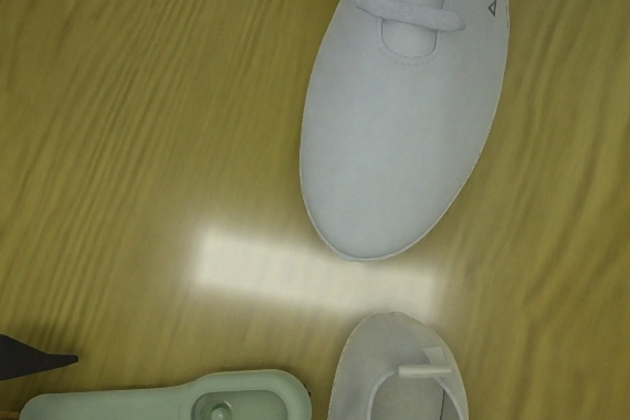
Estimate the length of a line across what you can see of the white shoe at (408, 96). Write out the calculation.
True span ≈ 8.6 cm
Endpoints: (310, 79), (496, 112)
Span in the image = √((496 − 310)² + (112 − 79)²) = 189 px
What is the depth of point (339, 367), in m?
0.364
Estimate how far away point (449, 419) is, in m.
0.362
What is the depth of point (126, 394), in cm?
36.8
